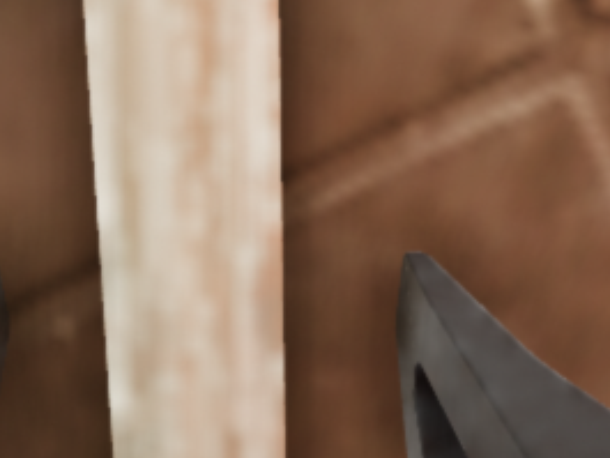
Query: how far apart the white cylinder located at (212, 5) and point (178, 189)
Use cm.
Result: 2.1
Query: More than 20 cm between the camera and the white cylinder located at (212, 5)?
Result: No.
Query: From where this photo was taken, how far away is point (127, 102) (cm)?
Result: 9.4
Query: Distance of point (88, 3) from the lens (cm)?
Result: 9.4
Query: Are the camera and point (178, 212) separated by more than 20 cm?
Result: No.
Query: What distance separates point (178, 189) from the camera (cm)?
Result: 9.7
